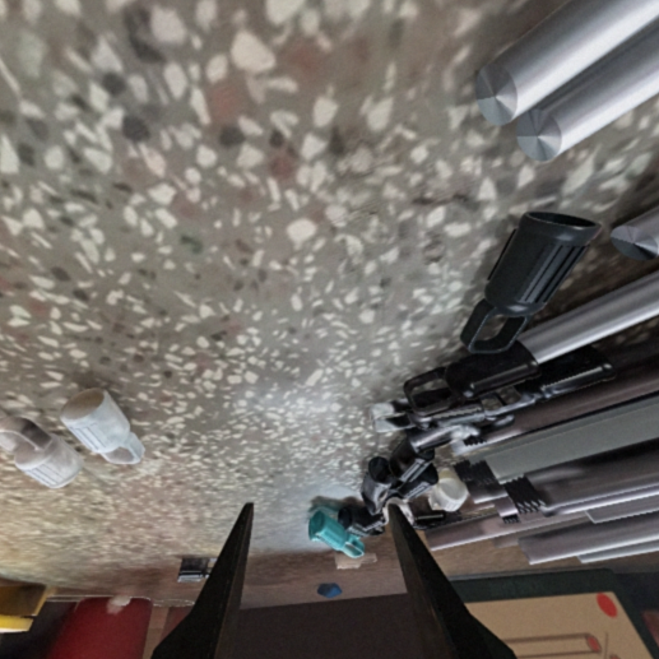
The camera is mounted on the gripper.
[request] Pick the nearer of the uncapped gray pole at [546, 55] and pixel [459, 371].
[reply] uncapped gray pole at [546, 55]
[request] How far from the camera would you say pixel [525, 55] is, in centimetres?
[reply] 7.1
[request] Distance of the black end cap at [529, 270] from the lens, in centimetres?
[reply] 12.4
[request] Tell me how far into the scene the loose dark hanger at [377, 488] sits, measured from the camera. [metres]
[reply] 0.289
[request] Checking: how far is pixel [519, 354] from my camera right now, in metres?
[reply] 0.176
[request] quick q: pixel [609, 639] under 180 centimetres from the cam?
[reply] Yes.
